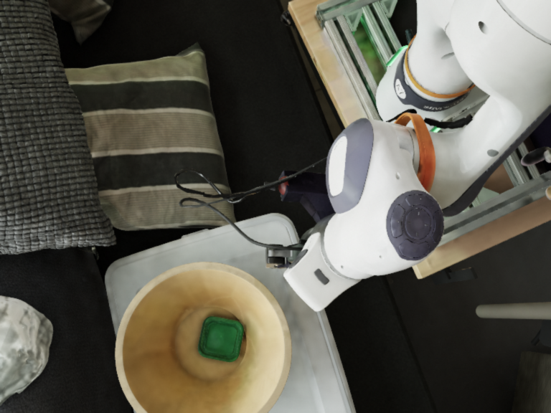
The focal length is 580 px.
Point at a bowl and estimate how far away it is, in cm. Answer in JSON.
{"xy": [156, 375], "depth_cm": 108.6}
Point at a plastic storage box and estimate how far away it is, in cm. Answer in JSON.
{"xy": [344, 394], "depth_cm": 113.2}
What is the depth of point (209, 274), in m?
1.07
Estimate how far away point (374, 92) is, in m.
1.07
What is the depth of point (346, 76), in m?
1.10
